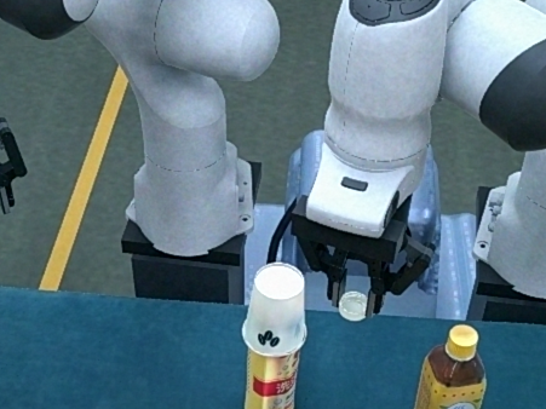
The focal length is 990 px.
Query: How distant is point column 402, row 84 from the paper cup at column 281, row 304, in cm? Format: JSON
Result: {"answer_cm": 35}
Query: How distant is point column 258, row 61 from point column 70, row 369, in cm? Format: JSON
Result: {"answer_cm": 46}
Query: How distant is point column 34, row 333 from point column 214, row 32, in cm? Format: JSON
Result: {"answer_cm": 47}
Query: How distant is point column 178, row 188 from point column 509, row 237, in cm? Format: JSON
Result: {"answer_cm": 45}
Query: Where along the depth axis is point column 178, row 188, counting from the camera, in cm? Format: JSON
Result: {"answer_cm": 132}
